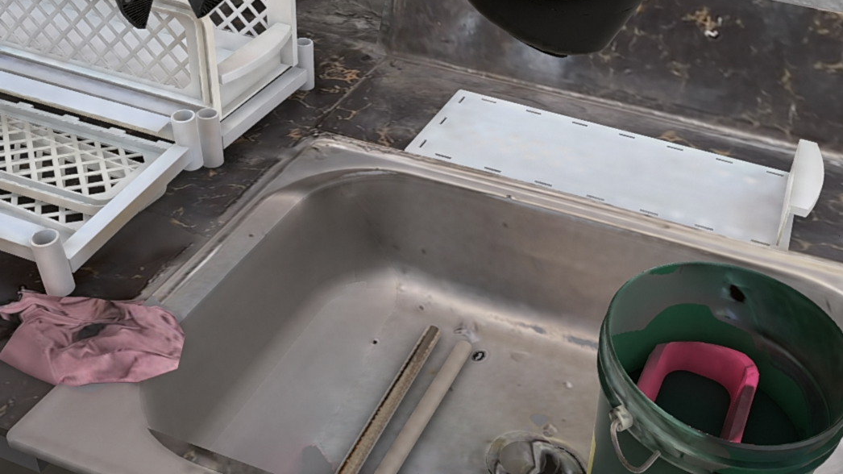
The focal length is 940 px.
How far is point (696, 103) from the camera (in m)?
1.01
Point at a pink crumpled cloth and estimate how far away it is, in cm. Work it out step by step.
Pixel: (128, 352)
Edge pixels: (11, 337), (181, 348)
Span in the image = √((181 − 11)² + (348 − 337)²) = 170 px
Actual span ≈ 11.7 cm
Depth = focal length × actual span ÷ span in the image = 940 × 11.7 ÷ 170 = 64.7 cm
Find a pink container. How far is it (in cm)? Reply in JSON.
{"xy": [728, 369], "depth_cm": 70.4}
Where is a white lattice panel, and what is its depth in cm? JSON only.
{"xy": [72, 124], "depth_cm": 87.8}
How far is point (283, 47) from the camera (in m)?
0.96
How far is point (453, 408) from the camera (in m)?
0.84
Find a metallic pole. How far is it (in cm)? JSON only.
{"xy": [357, 462], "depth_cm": 76.2}
